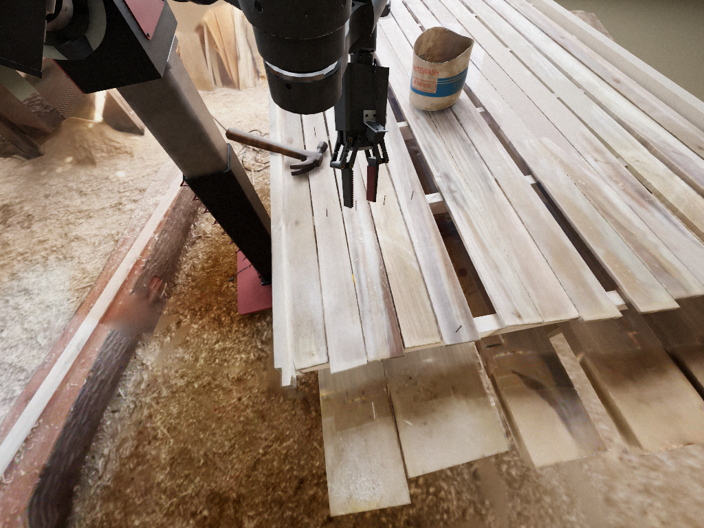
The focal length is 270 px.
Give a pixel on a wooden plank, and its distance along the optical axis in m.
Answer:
(642, 203), 0.615 m

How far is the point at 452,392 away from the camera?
54.9 centimetres

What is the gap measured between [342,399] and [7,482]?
4.659 ft

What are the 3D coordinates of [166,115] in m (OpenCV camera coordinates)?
(-0.492, -0.393, 0.724)

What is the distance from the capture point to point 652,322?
613 millimetres

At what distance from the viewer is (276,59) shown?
20.0cm

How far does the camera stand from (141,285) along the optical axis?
143.1 cm

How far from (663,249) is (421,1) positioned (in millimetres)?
1455

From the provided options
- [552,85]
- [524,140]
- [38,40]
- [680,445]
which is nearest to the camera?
[38,40]

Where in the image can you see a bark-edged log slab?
[52,448]

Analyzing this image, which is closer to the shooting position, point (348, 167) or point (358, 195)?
point (348, 167)

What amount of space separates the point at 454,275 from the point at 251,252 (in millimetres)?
986

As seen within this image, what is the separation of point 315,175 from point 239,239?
0.59 metres

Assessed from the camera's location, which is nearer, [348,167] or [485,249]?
[348,167]

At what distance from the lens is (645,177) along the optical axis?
65.3cm

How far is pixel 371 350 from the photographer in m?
0.50

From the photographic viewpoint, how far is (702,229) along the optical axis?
57.0 centimetres

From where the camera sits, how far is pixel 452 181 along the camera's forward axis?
2.282 feet

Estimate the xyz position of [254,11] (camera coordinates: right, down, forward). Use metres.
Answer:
(-0.062, -0.161, 0.174)
